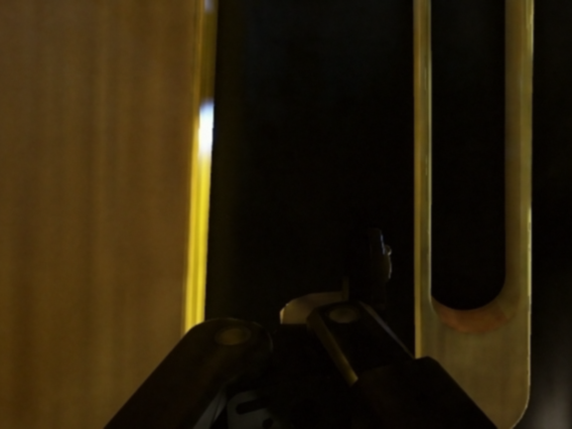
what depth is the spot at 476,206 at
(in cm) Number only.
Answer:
17.6
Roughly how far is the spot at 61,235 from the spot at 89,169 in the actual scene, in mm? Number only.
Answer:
17
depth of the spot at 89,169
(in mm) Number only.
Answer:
165
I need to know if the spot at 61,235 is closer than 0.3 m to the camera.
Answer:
Yes.
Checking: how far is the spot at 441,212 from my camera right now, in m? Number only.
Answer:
0.177
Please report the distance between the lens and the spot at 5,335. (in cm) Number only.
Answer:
17.3
